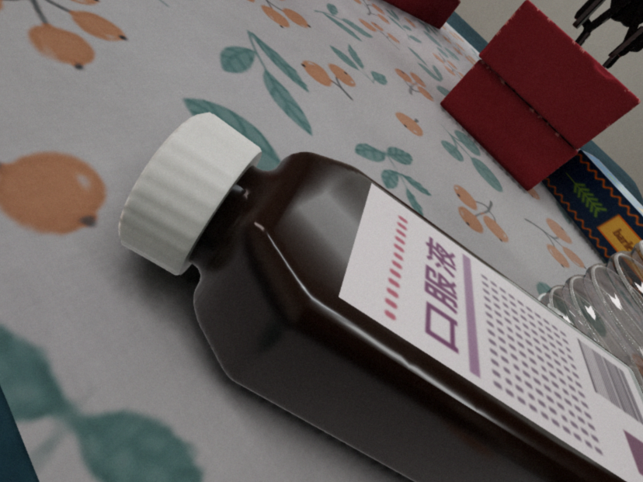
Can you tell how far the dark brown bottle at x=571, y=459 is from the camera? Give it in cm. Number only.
8.0
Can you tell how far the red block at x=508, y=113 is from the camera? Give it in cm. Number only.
32.4
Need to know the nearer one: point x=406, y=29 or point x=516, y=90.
point x=516, y=90
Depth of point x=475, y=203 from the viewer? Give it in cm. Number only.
25.5
